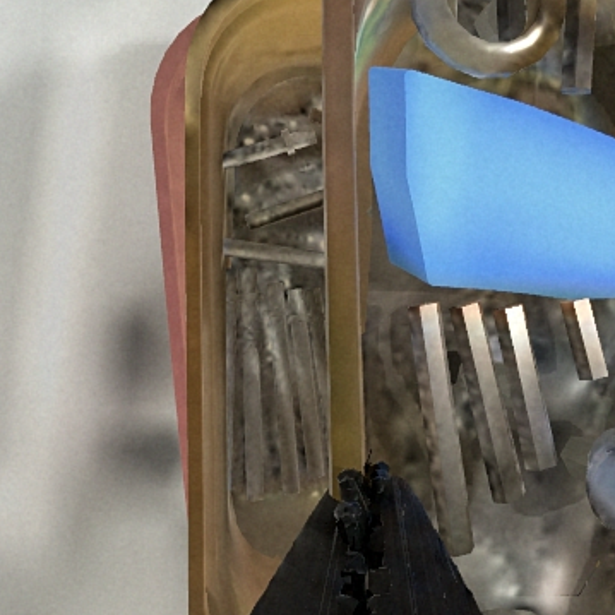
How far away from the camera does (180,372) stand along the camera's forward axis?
0.202 meters

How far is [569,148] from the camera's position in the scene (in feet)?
0.378

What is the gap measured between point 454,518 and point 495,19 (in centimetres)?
7.2

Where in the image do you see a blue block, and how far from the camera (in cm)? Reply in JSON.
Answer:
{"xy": [555, 184], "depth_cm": 11.5}

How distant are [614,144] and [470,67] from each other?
26 millimetres

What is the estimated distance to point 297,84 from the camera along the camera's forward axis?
0.234 meters

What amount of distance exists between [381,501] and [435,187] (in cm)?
4.8

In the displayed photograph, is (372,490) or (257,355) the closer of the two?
(372,490)

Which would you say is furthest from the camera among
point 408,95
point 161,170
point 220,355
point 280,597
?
point 220,355

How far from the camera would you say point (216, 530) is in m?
0.205

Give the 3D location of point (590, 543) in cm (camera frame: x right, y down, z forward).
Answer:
(4.4, 3.7, 12.8)

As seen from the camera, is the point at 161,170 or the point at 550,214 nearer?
the point at 550,214

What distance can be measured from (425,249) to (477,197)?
11mm

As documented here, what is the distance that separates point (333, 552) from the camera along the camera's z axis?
7.3 centimetres

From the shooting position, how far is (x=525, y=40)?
107mm

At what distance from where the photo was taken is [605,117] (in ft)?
0.420

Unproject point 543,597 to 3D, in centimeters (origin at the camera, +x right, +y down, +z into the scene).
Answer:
(3.7, 4.4, 12.8)

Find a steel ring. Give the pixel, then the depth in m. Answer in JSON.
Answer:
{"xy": [423, 7], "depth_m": 0.106}

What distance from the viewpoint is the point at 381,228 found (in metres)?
0.125
